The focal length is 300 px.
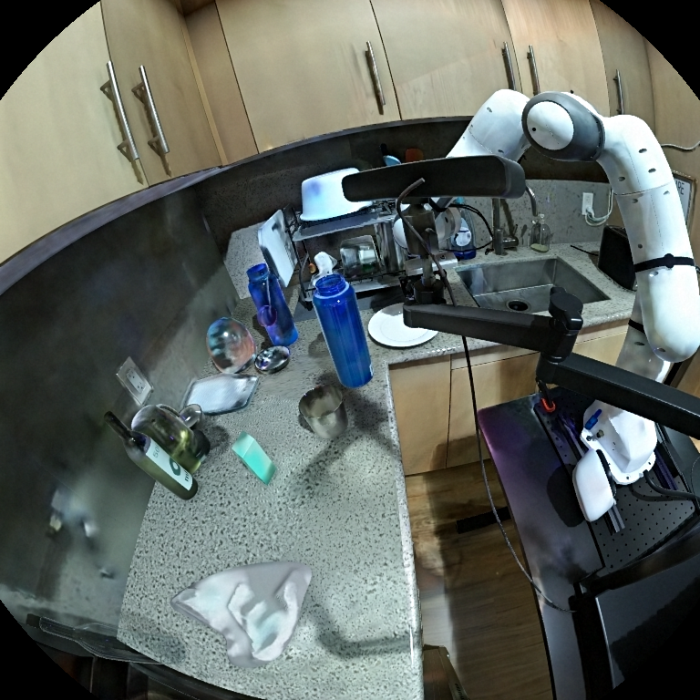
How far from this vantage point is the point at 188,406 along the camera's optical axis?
0.759 m

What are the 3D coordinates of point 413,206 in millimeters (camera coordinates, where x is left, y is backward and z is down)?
(-54, -229, -123)

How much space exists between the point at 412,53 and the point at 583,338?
1025 mm

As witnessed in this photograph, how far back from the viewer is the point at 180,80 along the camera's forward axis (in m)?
0.428

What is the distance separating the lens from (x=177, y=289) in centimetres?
86.5

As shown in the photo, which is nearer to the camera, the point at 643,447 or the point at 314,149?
the point at 643,447

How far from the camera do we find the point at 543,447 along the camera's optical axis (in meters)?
0.556

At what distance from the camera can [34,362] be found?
0.336m

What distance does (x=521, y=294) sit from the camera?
1.141 meters

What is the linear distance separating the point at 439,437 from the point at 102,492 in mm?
1094

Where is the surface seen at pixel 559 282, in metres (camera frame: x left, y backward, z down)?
(-0.948, -1.086, -0.308)

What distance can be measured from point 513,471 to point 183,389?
0.936 meters

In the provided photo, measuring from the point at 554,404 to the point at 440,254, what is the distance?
19.08 inches

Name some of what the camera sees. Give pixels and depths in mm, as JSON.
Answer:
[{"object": "blue water bottle", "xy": [352, 350], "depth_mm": 653}, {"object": "white rounded casing", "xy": [591, 487], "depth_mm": 350}, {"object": "black dish rack", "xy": [353, 223], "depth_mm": 972}, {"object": "crumpled cloth", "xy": [256, 598], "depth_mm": 370}]

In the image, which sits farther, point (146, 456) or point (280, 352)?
point (280, 352)

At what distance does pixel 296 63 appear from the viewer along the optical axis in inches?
20.78

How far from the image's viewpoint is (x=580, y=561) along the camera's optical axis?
13.19 inches

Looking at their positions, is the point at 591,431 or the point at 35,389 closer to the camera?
the point at 35,389
